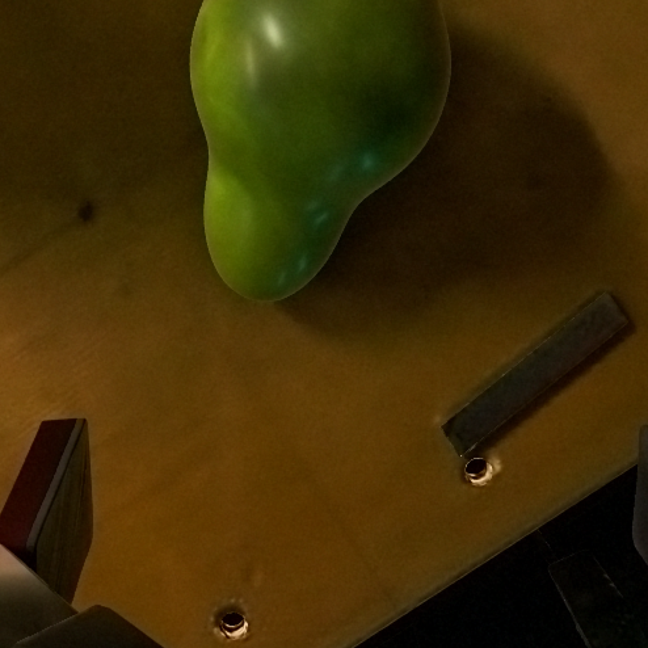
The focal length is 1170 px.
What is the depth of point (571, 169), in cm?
32.3
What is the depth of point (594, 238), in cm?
32.4
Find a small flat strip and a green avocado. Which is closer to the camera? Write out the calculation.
Small flat strip: pixel (602, 327), depth ≈ 32.1 cm
Green avocado: pixel (312, 47), depth ≈ 26.0 cm
Compare the depths: 26.0 < 32.1
Closer: green avocado
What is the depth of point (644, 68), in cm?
32.2
